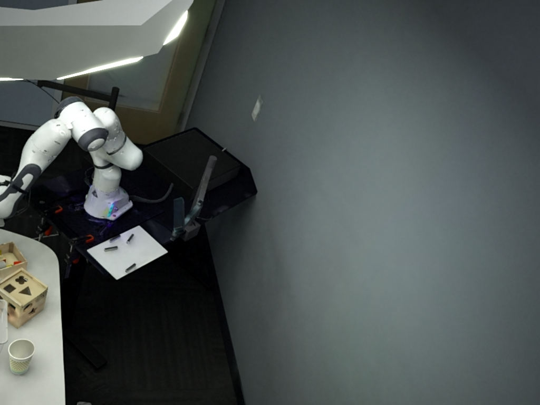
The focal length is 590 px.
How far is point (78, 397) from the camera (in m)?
2.915
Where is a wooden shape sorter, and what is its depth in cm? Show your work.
Location: (12, 283)
Opposite edges: (7, 276), (36, 315)
Span in pixels = √((36 − 7)² + (315 − 276)²) = 49 px
Actual span ≈ 19.7 cm
Distance from the camera = focal length × actual span / span in pixels = 590 × 19.7 / 49 = 237.2 cm
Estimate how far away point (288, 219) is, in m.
2.870
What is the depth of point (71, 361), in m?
3.048
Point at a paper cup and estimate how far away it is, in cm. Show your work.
Location: (17, 364)
Opposite edges: (21, 339), (21, 373)
Span in pixels = 373 − 339 = 34 px
Actual span ≈ 13.0 cm
Distance from the camera = focal length × actual span / span in pixels = 590 × 13.0 / 34 = 225.6 cm
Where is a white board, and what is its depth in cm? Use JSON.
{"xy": [143, 252], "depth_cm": 262.5}
